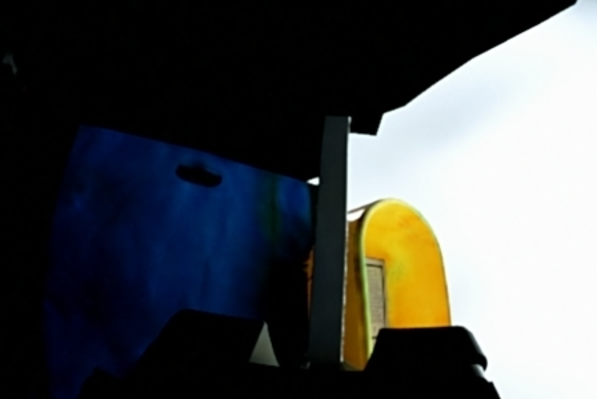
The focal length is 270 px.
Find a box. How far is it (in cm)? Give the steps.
Location: (331, 258)
Endpoints: (314, 242), (346, 243)
Size in the image = sqrt((346 - 314)**2 + (243 - 242)**2) = 32 px
Actual size ~ 1.6 cm
Depth = focal length * actual size / size in the image = 270 * 1.6 / 32 = 13.5 cm
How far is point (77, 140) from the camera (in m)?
0.226
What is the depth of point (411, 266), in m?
0.468
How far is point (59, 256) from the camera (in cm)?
18.7
